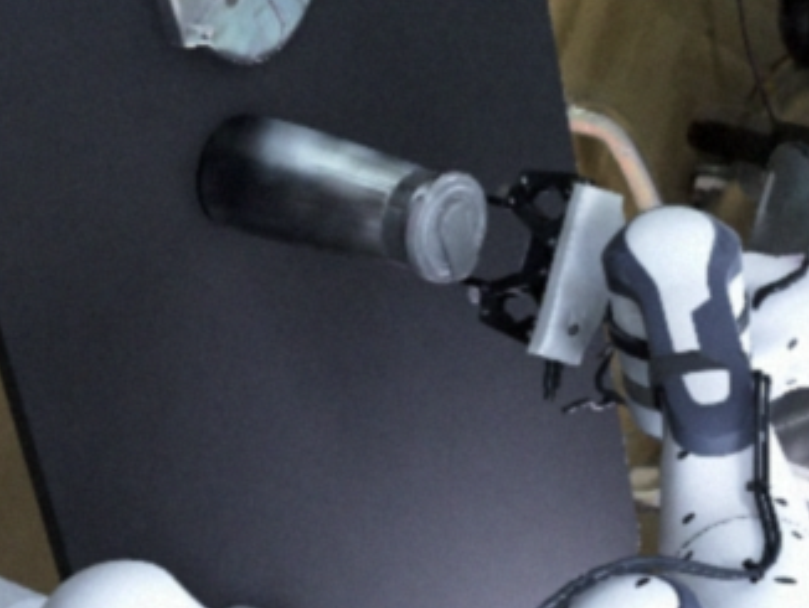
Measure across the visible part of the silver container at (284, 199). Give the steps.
Physical span ~ 9.4 cm
Edge pixels: (298, 247), (330, 134)
Apparent span = sqrt((330 - 298)**2 + (247 - 134)**2) = 117 px
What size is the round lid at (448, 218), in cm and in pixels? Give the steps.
Physical span ~ 8.6 cm
Edge pixels: (430, 279), (462, 173)
Apparent span = sqrt((462 - 430)**2 + (279 - 173)**2) = 111 px
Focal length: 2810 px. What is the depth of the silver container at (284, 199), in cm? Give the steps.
Distance from the camera = focal length * physical span / apparent span = 2810 * 9.4 / 117 = 225.8 cm
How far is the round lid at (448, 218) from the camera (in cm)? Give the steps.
Distance from the camera = focal length * physical span / apparent span = 2810 * 8.6 / 111 = 217.7 cm
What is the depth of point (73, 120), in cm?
217.2
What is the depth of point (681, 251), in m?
1.967
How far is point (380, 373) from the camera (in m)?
2.532
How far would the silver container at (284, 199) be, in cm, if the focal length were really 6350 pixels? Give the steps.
Distance from the camera = focal length * physical span / apparent span = 6350 * 9.4 / 117 = 510.2 cm
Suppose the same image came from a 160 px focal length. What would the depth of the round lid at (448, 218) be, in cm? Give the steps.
Distance from the camera = focal length * physical span / apparent span = 160 * 8.6 / 111 = 12.4 cm
